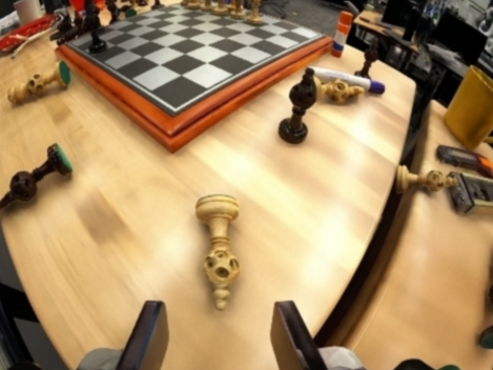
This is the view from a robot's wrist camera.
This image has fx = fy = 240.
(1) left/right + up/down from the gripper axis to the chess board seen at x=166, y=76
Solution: 56 mm left, then 137 mm up
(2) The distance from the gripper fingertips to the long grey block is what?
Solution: 290 mm
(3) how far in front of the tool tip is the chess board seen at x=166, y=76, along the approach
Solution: 180 mm
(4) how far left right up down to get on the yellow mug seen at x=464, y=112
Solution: 343 mm right, then 119 mm up
